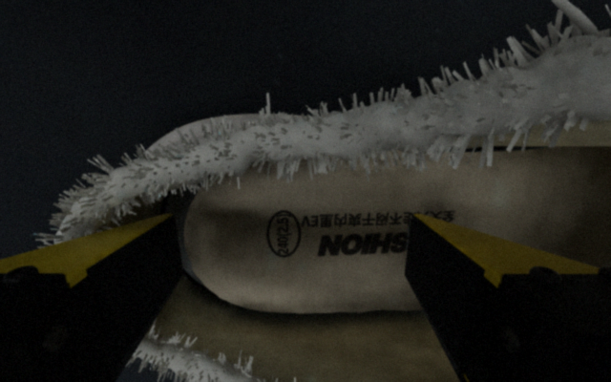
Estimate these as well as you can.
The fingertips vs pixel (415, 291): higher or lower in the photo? The fingertips are higher in the photo.
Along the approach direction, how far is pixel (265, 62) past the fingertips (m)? Pixel (265, 62) is 0.032 m ahead.
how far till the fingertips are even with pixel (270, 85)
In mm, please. Around 32 mm forward.
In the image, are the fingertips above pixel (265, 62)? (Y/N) N.
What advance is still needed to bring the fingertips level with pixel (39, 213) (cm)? 2.9 cm more.
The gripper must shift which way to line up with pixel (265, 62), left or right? Easy: left.
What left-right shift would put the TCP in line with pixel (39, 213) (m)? 0.104 m to the left, more or less.
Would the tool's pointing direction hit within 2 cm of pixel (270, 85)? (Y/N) N
